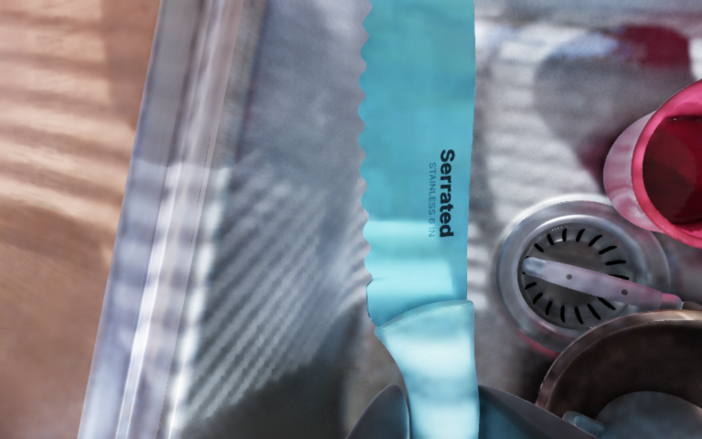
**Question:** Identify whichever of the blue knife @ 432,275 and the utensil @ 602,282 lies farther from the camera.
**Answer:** The utensil.

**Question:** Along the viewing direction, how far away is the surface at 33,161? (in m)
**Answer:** 0.19 m.

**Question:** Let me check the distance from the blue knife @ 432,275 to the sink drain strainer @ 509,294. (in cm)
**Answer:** 20 cm.

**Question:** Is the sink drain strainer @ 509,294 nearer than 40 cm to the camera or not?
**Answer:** Yep.

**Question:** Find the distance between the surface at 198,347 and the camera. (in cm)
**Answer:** 17 cm.

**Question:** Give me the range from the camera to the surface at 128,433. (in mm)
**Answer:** 168 mm.

